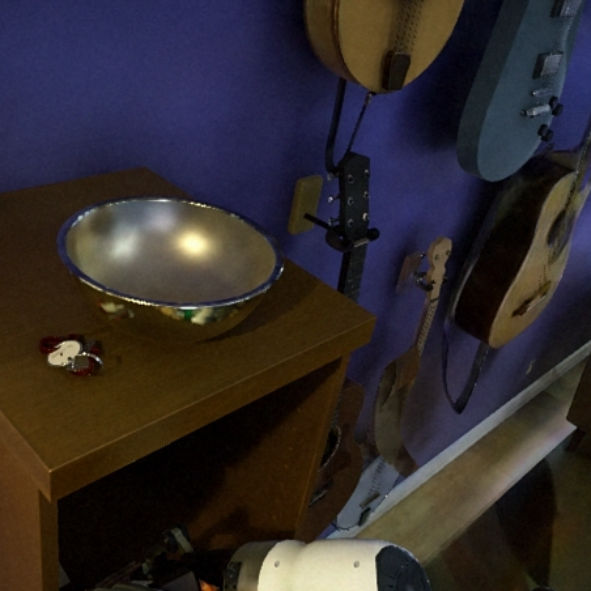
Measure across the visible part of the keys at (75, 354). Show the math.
Actual span ≈ 4.3 cm
Edge pixels: (47, 354), (100, 354)
Apparent span = 100 − 47 = 53 px
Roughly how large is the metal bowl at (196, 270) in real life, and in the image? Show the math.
Actual span ≈ 17.8 cm
Edge pixels: (60, 257), (274, 281)
Apparent span = √((274 − 60)² + (281 − 257)²) = 215 px
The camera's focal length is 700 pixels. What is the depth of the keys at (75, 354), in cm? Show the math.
Distance from the camera = focal length × actual span ÷ apparent span = 700 × 4.3 ÷ 53 = 56.8 cm
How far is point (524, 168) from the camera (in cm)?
160.0
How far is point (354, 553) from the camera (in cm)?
57.0
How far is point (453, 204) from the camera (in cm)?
166.4
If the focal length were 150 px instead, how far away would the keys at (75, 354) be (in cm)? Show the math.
Distance from the camera = focal length × actual span ÷ apparent span = 150 × 4.3 ÷ 53 = 12.2 cm
